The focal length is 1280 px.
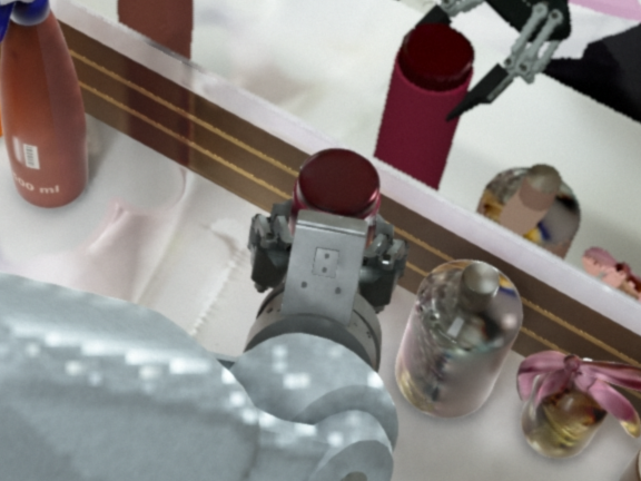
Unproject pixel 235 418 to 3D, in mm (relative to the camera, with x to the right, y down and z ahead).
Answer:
(-37, 77, 560)

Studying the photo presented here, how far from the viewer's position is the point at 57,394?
0.497m

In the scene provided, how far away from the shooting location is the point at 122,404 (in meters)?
0.518

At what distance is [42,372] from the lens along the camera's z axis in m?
0.491

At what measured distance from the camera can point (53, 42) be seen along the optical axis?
3.140ft

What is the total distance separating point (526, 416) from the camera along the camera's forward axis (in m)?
1.014

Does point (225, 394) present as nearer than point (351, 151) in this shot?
Yes

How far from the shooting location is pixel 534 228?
0.945m

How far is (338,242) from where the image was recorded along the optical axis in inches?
26.96

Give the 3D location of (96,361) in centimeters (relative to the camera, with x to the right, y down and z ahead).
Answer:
(-8.9, 4.8, 51.2)

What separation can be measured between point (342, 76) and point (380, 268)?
0.176 meters

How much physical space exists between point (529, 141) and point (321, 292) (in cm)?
25.4

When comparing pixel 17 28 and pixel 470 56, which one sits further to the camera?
pixel 17 28

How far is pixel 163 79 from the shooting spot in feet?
3.490

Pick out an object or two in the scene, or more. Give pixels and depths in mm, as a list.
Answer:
- reddish-brown spray bottle (28,21): 932 mm
- perfume bottle (582,390): 962 mm
- clear glass bottle (441,372): 972 mm

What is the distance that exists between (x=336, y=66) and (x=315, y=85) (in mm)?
34

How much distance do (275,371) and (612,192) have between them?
34.3 centimetres
